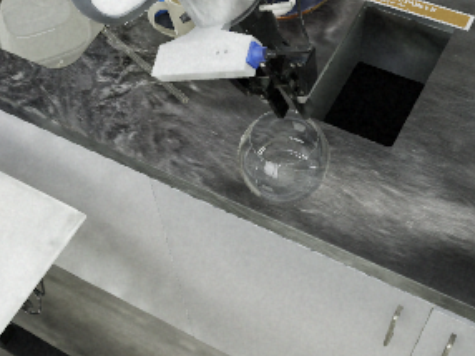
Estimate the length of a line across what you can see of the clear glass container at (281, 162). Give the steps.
True span ~ 12.3 cm
Edges: (250, 190), (316, 124)
Apparent span = sqrt((316 - 250)**2 + (190 - 124)**2) = 93 px
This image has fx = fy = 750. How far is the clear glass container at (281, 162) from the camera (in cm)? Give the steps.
Depth = focal length * true span / apparent span = 750 * 12.3 / 93 = 99.2 cm
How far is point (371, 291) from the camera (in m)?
1.077
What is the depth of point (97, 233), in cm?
151.6
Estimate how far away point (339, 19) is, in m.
1.205
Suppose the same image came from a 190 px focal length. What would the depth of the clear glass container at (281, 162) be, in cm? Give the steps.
Depth = focal length * true span / apparent span = 190 * 12.3 / 93 = 25.1 cm
